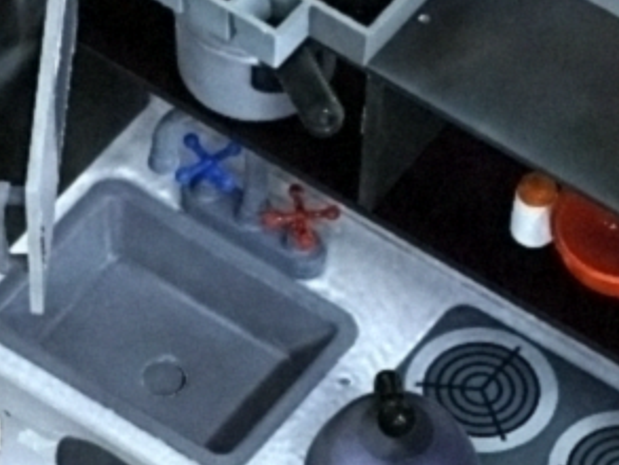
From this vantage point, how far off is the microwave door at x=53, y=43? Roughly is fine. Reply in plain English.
Maybe 3.7 m.
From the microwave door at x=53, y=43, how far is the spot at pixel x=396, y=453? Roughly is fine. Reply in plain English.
I get 0.4 m.
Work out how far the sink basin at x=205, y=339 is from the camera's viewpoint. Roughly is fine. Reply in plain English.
Its depth is about 4.1 m.
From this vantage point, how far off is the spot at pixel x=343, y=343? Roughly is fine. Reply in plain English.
Its depth is about 4.0 m.
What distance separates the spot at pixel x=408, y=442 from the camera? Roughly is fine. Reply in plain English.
Depth: 3.8 m.
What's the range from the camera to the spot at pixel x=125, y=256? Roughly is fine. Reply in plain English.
Close to 4.1 m.
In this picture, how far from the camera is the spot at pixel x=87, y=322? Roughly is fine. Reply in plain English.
4.1 m, roughly.
